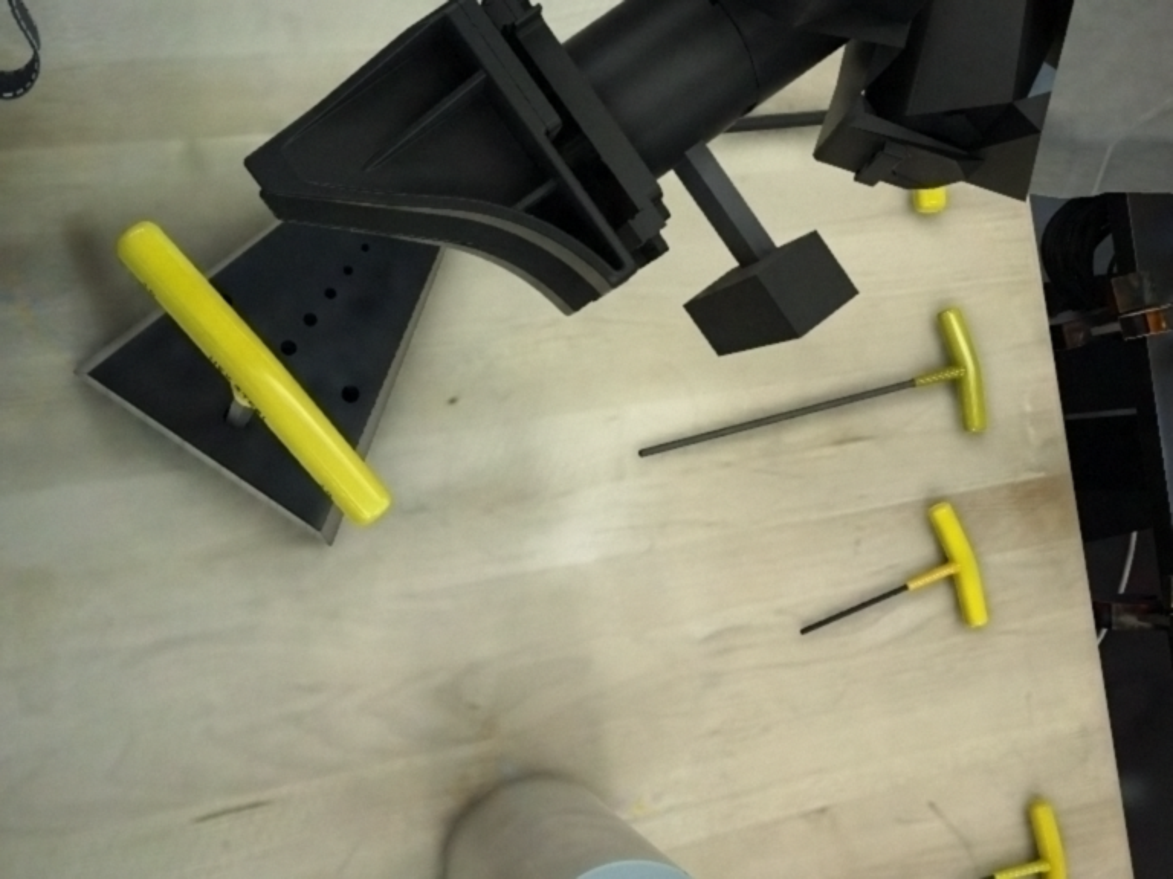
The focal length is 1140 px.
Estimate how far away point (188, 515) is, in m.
0.584
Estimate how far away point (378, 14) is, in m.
0.624
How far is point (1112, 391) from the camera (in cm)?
158.5
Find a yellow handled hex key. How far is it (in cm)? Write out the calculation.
Position in the image: (199, 312)
Edges: (121, 235), (362, 524)
Apparent span = sqrt((362 - 121)^2 + (524 - 235)^2) = 376 px
True span ≈ 12.7 cm
Distance = focal length * true span / apparent span = 1140 * 12.7 / 376 = 38.5 cm
